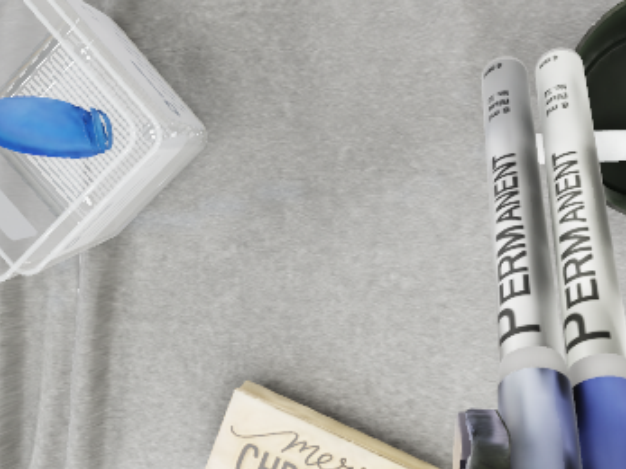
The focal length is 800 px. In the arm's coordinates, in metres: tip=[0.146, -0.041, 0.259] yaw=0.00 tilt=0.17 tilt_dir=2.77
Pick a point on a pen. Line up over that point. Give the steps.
Pen: at (511, 114)
Where the gripper would land: (555, 279)
Offset right in the image ≈ -0.018 m
Offset up in the image ≈ 0.073 m
Image right, in the arm's axes = (cos(yaw), sin(yaw)) = (cos(0.00), sin(0.00)) = (1.000, 0.000)
Image up, in the arm's axes = (-sin(yaw), cos(yaw)) = (0.000, 1.000)
Move = offset right * image right + offset up * image up = -0.018 * (1.000, 0.000) + 0.073 * (0.000, 1.000) = (-0.018, 0.073) m
Target = tip + move = (0.146, -0.041) + (-0.018, 0.073) = (0.128, 0.032) m
Distance to move = sqrt((-0.018)^2 + 0.073^2) = 0.075 m
Lined up already (within 0.02 m)? 0.075 >= 0.02, so no
